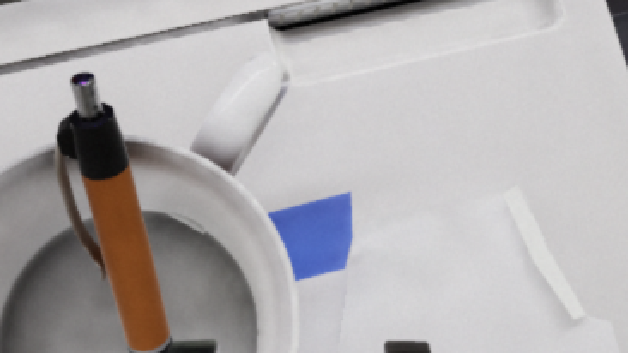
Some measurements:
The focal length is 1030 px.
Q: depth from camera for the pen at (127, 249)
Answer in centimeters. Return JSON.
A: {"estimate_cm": 25.4}
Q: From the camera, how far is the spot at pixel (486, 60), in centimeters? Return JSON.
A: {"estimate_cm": 35.8}
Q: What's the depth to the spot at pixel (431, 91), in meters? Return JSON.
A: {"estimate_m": 0.354}
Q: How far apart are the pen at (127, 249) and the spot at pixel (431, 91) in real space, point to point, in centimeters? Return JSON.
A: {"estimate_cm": 14.1}
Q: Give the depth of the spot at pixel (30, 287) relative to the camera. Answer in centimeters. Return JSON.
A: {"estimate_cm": 32.4}
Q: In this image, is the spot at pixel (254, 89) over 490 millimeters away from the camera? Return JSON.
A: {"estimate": false}
